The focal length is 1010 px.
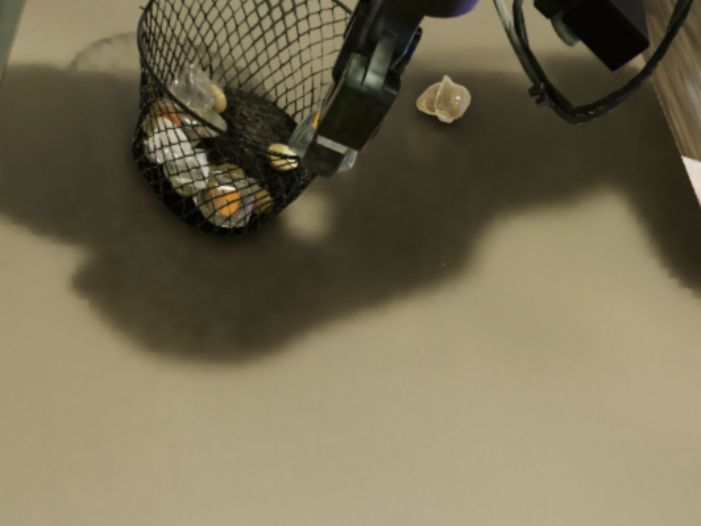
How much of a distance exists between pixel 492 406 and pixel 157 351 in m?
0.23

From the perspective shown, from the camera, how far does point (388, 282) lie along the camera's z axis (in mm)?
736

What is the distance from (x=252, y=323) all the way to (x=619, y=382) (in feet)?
0.96

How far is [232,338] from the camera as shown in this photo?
0.65 m

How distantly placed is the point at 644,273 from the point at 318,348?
341 millimetres

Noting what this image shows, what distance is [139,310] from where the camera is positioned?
2.080ft

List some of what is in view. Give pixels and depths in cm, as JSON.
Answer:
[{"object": "clear packet", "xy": [434, 102], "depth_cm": 87.6}, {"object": "black wire basket", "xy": [178, 204], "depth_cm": 69.8}]

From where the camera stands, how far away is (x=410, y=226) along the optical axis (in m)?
0.79

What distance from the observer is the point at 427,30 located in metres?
0.98

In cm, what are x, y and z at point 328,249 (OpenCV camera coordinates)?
(-1.6, -1.0, 73.4)

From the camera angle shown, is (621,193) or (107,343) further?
(621,193)

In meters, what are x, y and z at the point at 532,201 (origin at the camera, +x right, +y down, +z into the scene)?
(0.158, -0.054, 0.870)

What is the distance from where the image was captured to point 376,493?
2.022 feet

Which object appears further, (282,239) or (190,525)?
(282,239)

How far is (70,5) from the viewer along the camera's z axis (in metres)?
0.80

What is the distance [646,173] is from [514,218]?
202 millimetres

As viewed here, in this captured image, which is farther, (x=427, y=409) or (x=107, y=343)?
(x=427, y=409)

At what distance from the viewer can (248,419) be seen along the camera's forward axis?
2.015 ft
